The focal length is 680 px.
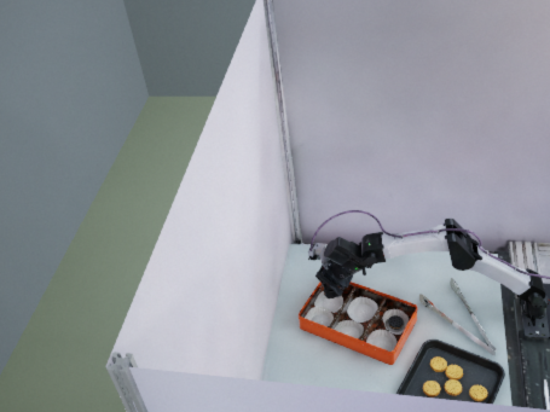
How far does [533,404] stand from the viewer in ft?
6.075

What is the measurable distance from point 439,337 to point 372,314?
213 mm

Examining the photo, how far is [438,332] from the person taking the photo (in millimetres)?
2059

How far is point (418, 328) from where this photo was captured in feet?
6.822

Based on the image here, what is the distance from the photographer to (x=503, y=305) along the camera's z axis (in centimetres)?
213.5

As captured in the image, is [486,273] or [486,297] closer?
[486,273]

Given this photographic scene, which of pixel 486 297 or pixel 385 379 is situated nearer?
pixel 385 379

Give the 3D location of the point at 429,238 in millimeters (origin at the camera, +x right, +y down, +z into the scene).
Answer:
(427, 90, 1876)

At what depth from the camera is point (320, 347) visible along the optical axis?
2.062 metres

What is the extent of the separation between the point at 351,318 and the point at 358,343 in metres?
0.122

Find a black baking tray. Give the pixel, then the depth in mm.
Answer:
(430,349), 2014 mm

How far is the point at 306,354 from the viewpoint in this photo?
204.8 cm

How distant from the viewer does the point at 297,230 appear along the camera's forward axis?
7.876 ft

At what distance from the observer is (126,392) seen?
991mm

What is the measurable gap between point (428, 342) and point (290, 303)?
1.494ft

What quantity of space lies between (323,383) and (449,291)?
0.524 metres

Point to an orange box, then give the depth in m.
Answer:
(348, 340), 2.021 m

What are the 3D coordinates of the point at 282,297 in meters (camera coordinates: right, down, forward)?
(0.024, 0.302, 2.224)

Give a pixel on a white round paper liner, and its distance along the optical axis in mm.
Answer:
(366,308), 2151 mm
